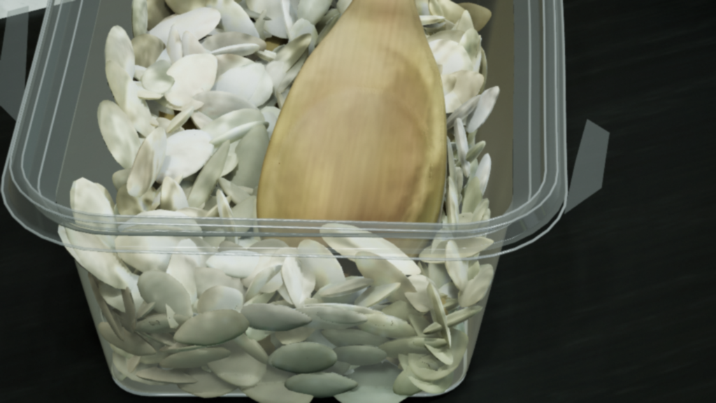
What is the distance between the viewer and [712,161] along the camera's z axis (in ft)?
2.546

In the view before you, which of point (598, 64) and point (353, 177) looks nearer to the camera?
point (353, 177)

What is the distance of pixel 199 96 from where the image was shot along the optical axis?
0.746m

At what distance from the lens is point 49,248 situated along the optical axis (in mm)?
747

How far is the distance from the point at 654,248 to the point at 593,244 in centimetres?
1.6

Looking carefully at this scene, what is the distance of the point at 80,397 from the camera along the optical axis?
69.5 centimetres

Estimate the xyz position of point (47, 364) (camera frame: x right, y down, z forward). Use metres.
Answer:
(-0.080, 0.042, 0.705)

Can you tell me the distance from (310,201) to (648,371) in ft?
0.319

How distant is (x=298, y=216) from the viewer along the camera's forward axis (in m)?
0.699

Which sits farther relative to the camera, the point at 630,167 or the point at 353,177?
the point at 630,167

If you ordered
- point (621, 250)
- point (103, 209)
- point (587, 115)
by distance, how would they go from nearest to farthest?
point (103, 209)
point (621, 250)
point (587, 115)

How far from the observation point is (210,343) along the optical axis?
2.215 feet

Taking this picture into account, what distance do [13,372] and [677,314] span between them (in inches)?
6.86

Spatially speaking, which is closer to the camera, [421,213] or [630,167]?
[421,213]

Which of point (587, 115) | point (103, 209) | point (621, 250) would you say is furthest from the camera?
point (587, 115)

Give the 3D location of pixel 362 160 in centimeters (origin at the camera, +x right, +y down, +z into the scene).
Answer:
(0.1, -1.1, 71.2)

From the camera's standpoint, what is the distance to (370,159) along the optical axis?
712mm

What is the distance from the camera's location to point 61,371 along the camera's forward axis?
70.3 cm

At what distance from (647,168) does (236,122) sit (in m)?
0.121

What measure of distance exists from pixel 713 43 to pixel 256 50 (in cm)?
14.9

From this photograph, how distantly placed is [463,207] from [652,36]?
13.2 centimetres

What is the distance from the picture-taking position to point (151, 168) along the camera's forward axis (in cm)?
70.2

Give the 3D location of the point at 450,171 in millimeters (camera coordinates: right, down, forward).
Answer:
(24, -8, 720)
